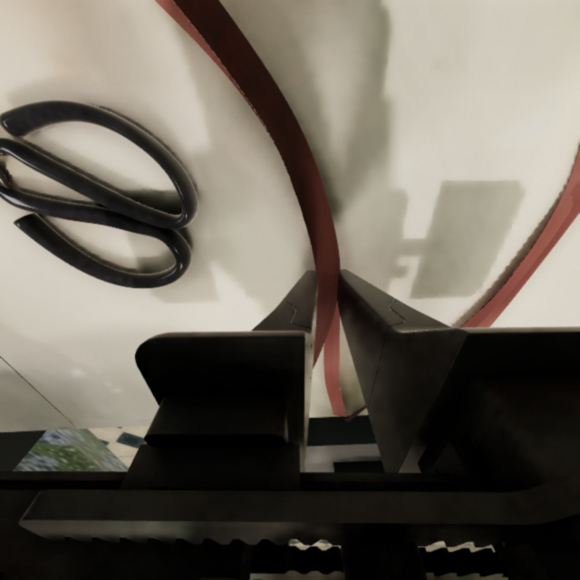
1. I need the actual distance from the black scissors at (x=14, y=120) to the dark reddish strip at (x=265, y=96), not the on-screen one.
4 inches
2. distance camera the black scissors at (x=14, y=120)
4 inches
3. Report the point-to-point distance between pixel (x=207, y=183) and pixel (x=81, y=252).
3 inches
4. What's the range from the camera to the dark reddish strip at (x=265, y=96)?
3 inches
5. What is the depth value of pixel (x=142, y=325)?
6 inches
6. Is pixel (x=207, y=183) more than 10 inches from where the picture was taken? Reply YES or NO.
NO
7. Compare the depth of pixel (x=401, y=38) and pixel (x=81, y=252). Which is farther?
pixel (x=81, y=252)
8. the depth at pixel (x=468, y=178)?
4 inches
